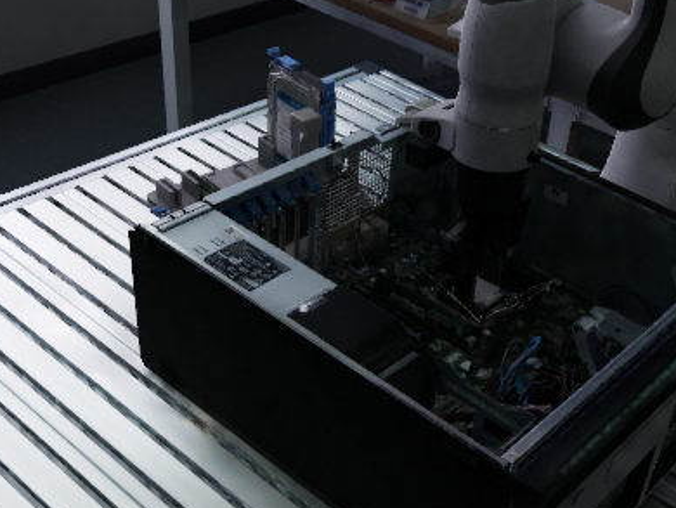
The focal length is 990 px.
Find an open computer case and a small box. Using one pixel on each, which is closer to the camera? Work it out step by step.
Open computer case: pixel (435, 423), depth ≈ 73.3 cm
Small box: pixel (416, 4), depth ≈ 201.7 cm
Comparison: 73.3 < 201.7
Answer: open computer case
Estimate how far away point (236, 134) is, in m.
1.405
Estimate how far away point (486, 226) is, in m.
1.028
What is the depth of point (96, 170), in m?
1.305
